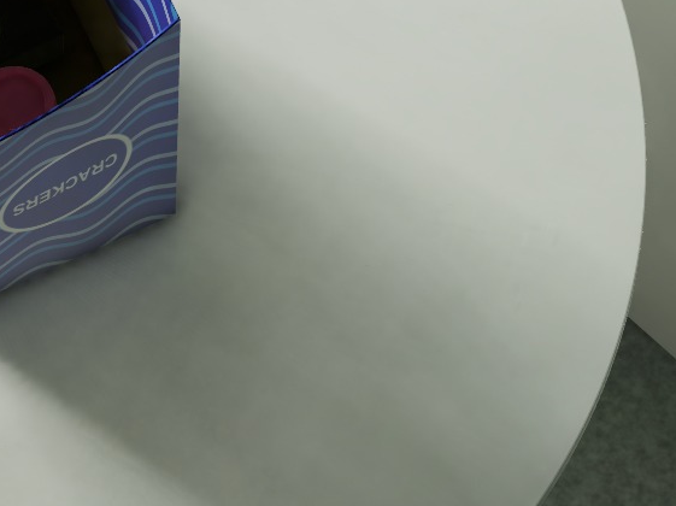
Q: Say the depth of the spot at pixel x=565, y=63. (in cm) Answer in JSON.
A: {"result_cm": 372}
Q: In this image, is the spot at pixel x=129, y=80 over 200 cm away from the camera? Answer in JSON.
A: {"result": true}
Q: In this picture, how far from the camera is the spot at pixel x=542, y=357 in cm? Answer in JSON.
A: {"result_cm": 363}
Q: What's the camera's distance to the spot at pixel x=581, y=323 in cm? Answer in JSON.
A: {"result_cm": 364}
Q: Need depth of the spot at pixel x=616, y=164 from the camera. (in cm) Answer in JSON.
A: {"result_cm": 369}
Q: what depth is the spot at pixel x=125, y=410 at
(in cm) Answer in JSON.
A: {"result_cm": 360}
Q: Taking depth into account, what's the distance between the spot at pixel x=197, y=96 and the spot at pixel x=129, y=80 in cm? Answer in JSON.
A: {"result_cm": 23}
